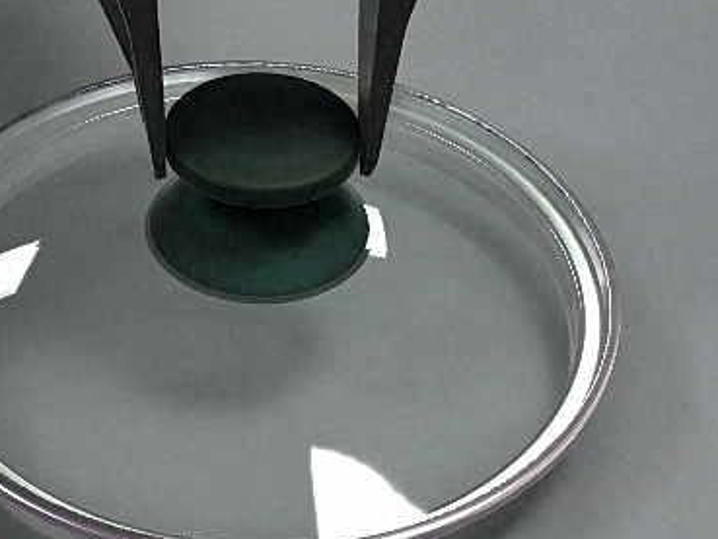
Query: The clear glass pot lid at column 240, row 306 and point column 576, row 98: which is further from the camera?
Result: Point column 576, row 98
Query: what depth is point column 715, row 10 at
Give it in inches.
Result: 23.1 in
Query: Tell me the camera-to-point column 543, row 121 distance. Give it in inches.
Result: 20.1 in
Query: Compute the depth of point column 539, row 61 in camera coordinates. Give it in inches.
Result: 21.4 in
